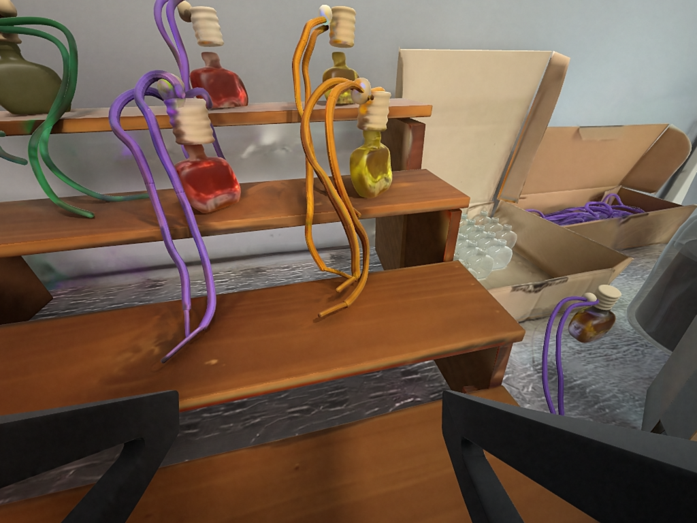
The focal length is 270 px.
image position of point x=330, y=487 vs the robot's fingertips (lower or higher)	Lower
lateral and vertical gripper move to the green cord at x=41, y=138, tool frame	Left by 179 millimeters, up by 121 millimeters
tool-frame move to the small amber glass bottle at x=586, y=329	Right by 255 millimeters, down by 29 millimeters, forward by 187 millimeters
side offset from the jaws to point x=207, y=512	Left by 55 millimeters
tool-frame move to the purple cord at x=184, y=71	Left by 92 millimeters, up by 164 millimeters, forward by 90 millimeters
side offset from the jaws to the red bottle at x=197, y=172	Left by 78 millimeters
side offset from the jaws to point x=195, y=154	Left by 80 millimeters
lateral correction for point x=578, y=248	Right
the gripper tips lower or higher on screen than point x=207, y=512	Higher
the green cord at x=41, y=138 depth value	168 millimeters
